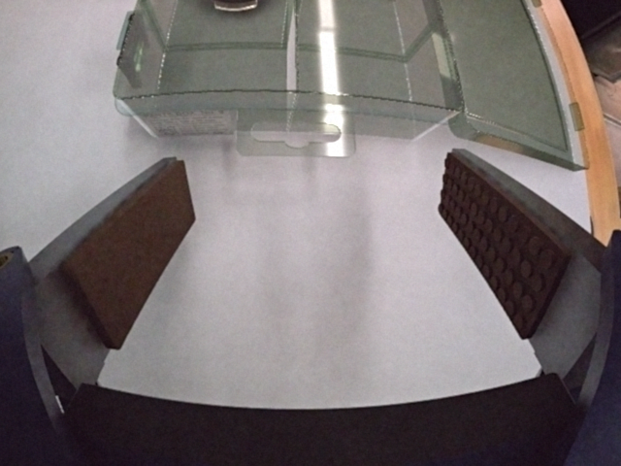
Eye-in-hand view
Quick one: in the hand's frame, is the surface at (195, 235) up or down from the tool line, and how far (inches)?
down: 1.3
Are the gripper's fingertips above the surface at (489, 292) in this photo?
yes
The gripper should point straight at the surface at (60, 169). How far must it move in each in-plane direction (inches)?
left: 4.9, up: 0.0
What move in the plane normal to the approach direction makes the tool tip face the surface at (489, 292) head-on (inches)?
right: 3.7, down: 2.7
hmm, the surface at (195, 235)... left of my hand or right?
left
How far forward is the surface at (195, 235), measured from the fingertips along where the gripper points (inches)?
0.5
